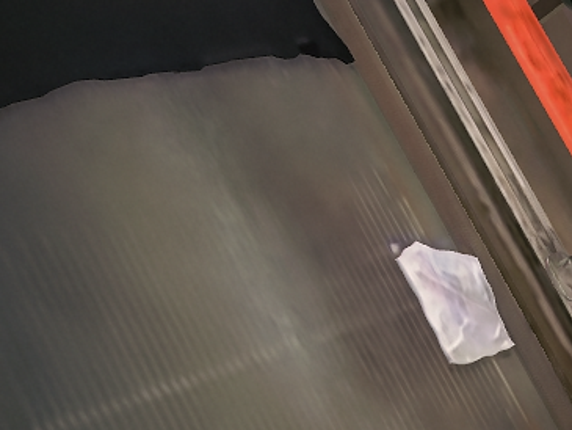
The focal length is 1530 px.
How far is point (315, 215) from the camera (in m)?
1.296
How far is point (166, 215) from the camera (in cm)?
116.7
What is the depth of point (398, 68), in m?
1.513
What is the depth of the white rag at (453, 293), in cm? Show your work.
Actual size ≈ 11.0 cm
Edges: (430, 248), (486, 356)
Apparent size = sqrt((486 - 430)^2 + (356 - 248)^2) = 122 px
Depth = focal length * actual size / apparent size = 1530 * 11.0 / 122 = 138.0 cm
